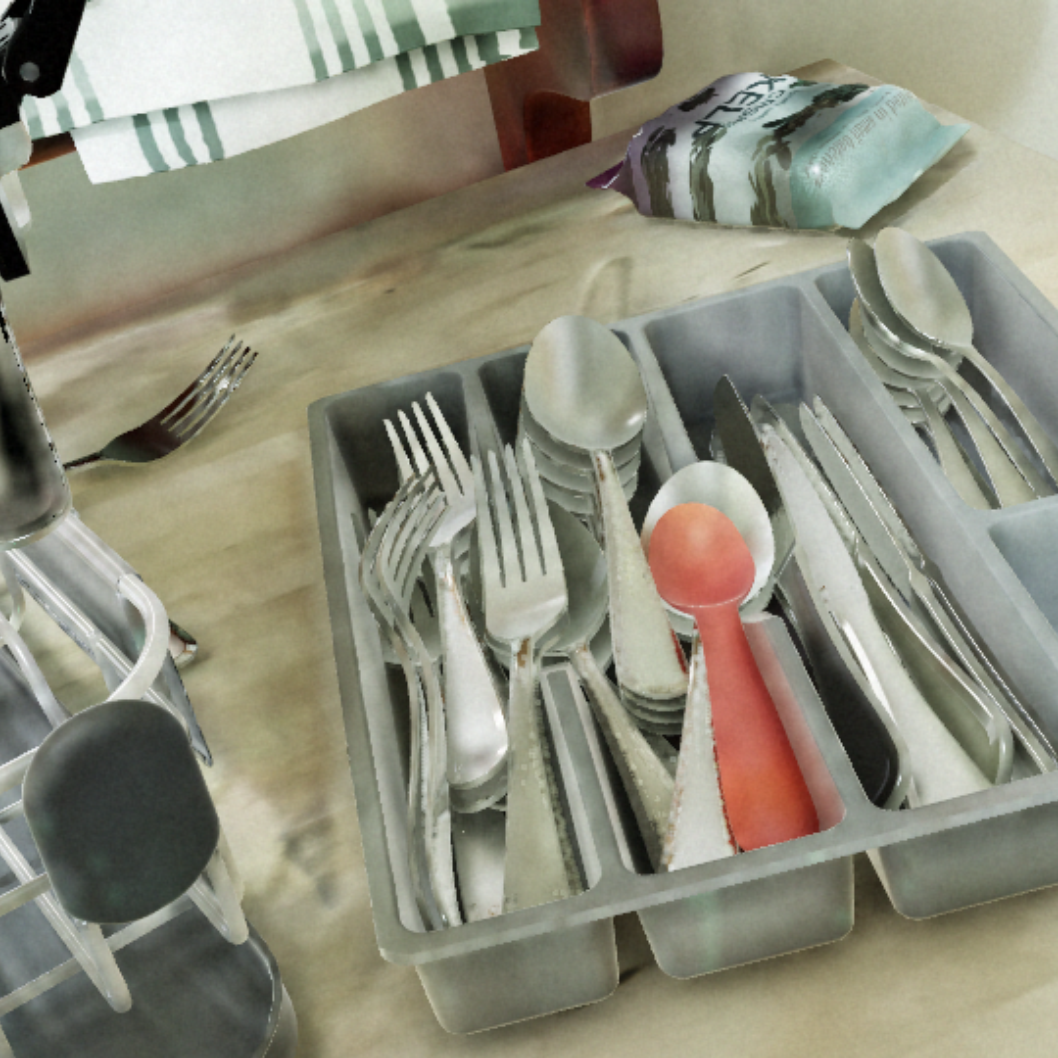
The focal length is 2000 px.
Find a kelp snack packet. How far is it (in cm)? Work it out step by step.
Location: (716, 149)
Opposite edges: (631, 140), (934, 164)
Span in the image = sqrt((934 - 631)^2 + (164 - 140)^2) = 304 px
Actual span ≈ 13.3 cm
Distance = focal length * actual span / span in the image = 2000 * 13.3 / 304 = 87.5 cm
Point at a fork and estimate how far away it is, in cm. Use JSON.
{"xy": [522, 608], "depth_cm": 62.7}
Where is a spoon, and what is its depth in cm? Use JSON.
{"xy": [931, 310], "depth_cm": 70.6}
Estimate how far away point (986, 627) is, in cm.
57.2
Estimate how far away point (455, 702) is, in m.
0.601
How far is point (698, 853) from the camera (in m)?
0.525
